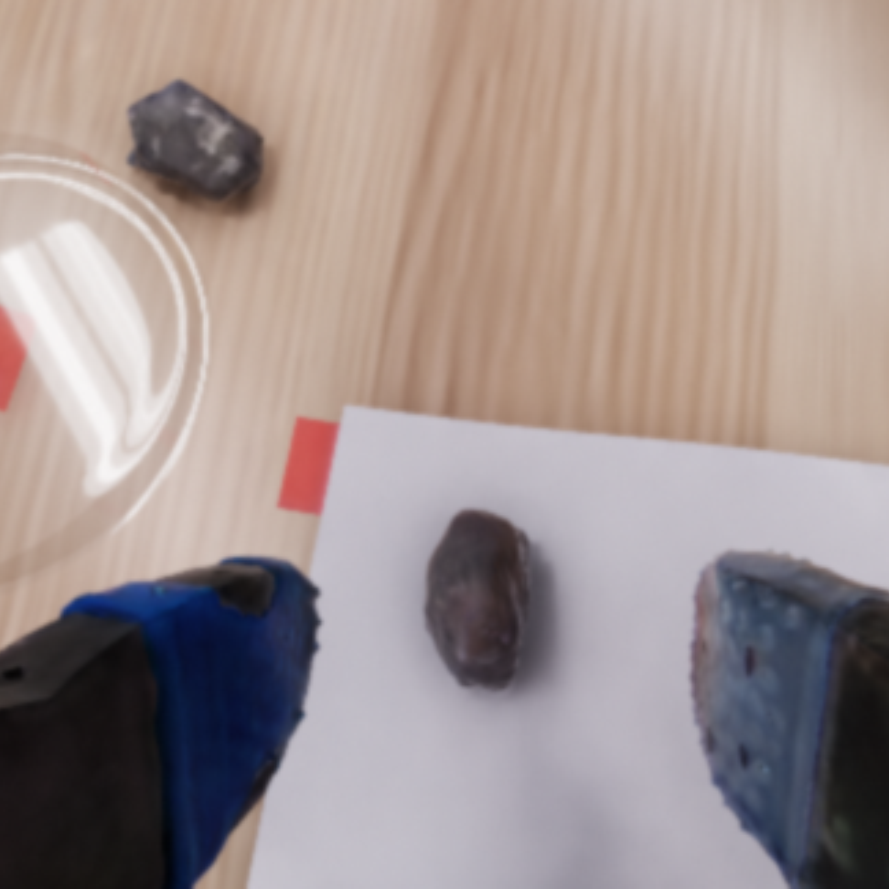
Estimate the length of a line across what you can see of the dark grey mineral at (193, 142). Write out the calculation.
Real size ~ 1.9 cm
Opposite edges: (176, 183), (213, 99)
Size in the image = sqrt((213 - 176)**2 + (183 - 99)**2) = 92 px
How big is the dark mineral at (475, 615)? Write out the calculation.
Real size ~ 3.1 cm
Opposite edges: (470, 685), (483, 510)
Size in the image = sqrt((483 - 470)**2 + (685 - 510)**2) = 175 px
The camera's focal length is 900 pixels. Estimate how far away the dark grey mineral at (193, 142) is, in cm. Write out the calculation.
Distance = focal length * real size / size in the image = 900 * 1.9 / 92 = 18.6 cm
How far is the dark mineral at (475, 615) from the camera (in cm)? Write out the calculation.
Distance = focal length * real size / size in the image = 900 * 3.1 / 175 = 15.9 cm
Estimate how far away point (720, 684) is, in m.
0.10
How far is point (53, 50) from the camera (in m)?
0.21
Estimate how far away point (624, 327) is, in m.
0.19
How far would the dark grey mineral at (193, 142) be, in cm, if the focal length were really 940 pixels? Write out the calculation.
Distance = focal length * real size / size in the image = 940 * 1.9 / 92 = 19.4 cm
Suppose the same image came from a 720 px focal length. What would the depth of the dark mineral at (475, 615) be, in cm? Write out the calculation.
Distance = focal length * real size / size in the image = 720 * 3.1 / 175 = 12.8 cm
